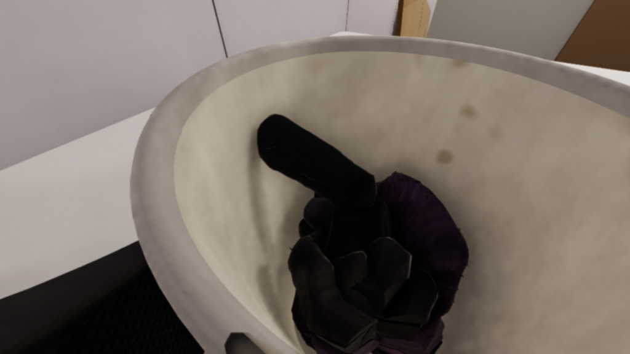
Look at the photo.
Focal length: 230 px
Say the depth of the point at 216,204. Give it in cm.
4.5 centimeters
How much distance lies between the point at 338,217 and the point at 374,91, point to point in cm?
4.4 centimeters
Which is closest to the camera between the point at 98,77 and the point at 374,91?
the point at 374,91
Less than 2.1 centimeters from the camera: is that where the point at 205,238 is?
no
